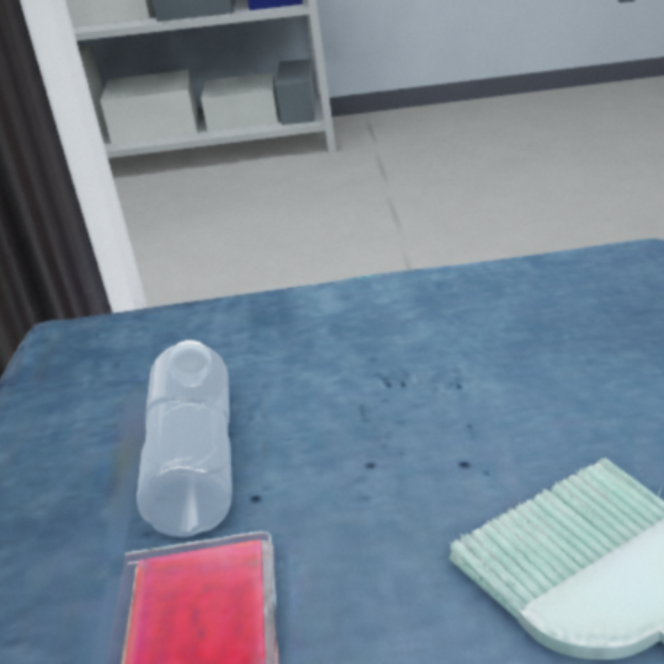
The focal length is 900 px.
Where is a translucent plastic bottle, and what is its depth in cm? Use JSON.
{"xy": [175, 436], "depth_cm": 54.8}
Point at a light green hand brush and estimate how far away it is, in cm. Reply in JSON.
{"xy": [561, 555], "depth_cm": 49.9}
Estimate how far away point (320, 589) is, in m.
0.507
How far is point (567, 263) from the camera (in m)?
0.830
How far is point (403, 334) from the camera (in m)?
0.742
